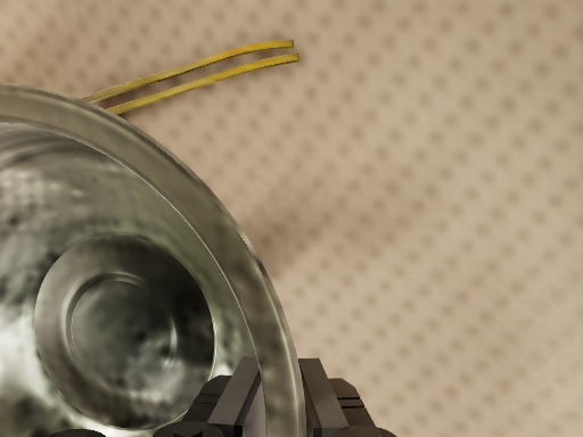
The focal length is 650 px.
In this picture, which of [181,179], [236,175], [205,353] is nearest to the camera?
[181,179]

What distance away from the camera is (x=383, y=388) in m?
0.250

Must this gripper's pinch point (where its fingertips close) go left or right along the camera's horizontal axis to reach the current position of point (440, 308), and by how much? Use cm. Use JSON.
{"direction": "right", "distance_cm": 5.8}

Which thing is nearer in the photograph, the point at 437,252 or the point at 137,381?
the point at 137,381

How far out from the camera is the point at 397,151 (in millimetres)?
235

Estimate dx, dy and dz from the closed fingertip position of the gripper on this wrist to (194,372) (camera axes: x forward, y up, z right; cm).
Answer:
(3.9, -0.1, -2.5)

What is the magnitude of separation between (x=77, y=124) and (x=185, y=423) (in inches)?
2.39

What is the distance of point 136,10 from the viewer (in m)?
0.252

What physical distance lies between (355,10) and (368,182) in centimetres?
6.2

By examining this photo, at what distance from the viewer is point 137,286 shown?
0.186 metres

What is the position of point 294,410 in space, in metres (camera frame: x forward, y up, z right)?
(0.122, -0.036, 0.001)

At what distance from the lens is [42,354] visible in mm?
198

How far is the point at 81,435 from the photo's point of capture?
0.106 metres

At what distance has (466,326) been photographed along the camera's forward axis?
23.9 cm

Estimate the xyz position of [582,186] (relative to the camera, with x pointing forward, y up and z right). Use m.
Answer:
(0.222, 0.011, 0.100)

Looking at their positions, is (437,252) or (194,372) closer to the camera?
(194,372)

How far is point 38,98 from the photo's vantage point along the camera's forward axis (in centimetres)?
12.8

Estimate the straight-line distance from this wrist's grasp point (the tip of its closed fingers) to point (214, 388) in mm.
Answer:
17

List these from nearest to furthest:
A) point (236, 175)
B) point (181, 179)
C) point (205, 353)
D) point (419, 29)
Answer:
point (181, 179)
point (205, 353)
point (419, 29)
point (236, 175)

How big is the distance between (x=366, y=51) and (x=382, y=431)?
0.509 ft

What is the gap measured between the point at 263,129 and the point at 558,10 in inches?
4.34

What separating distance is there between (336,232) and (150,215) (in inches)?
3.41

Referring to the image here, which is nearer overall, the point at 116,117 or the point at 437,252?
the point at 116,117

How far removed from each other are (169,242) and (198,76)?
0.299 ft

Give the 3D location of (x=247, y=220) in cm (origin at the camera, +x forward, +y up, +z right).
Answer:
(25.3, -0.1, -1.7)

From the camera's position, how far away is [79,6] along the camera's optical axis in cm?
25.8

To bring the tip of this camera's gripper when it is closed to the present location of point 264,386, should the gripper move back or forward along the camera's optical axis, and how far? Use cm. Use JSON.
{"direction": "back", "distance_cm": 2.4}
